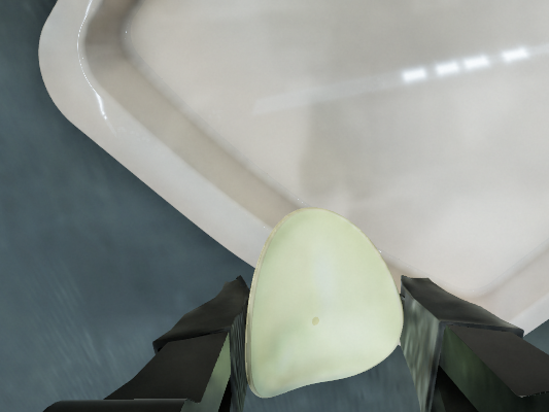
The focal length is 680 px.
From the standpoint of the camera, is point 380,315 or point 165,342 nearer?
point 165,342

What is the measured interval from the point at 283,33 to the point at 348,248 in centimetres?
5.3

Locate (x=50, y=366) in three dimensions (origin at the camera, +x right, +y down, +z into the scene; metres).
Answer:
(-0.073, 0.052, 0.223)

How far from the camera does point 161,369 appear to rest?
11.1cm

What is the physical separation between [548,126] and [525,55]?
20 mm

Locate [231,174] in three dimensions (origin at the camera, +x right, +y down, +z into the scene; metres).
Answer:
(-0.011, -0.008, 0.175)

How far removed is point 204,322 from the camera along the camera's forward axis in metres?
0.130

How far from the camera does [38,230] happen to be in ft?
0.639

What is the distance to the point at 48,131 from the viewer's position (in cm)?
17.8

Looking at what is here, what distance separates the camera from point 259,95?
16.8 cm

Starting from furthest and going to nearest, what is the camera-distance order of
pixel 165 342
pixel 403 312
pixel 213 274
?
pixel 213 274 → pixel 403 312 → pixel 165 342

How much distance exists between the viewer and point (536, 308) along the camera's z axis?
18.7 centimetres

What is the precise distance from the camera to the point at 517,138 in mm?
171

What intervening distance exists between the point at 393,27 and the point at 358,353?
76mm

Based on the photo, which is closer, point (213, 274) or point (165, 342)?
point (165, 342)

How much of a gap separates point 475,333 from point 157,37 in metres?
0.097

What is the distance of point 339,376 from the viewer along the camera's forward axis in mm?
166
